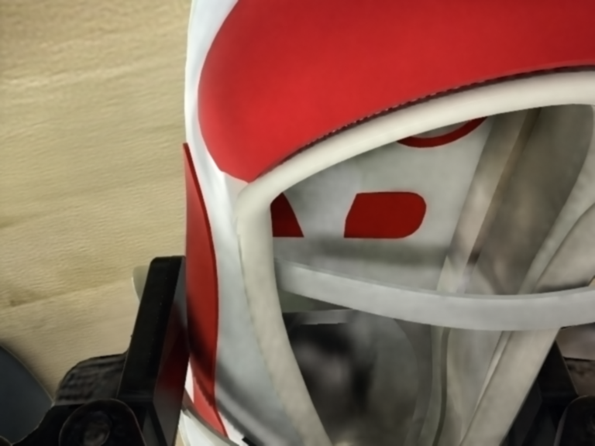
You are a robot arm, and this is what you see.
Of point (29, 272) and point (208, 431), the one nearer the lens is point (208, 431).
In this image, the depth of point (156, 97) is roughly 0.198 meters.
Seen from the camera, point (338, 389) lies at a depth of 0.124 meters.
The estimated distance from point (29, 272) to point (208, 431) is 0.166 meters.
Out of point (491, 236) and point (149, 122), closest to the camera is point (491, 236).
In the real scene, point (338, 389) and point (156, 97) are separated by 0.123 meters, point to point.
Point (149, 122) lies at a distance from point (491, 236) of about 0.132 meters.
